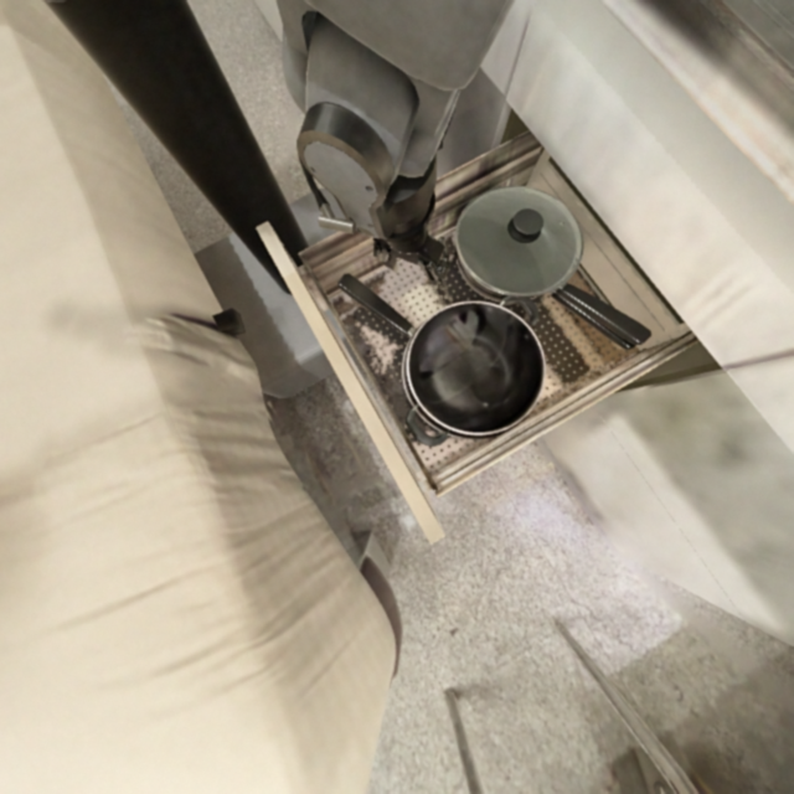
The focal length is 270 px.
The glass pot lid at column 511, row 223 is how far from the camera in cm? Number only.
45.8

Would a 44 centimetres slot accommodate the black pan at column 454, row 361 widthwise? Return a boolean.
true

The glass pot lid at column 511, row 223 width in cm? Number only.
22.0

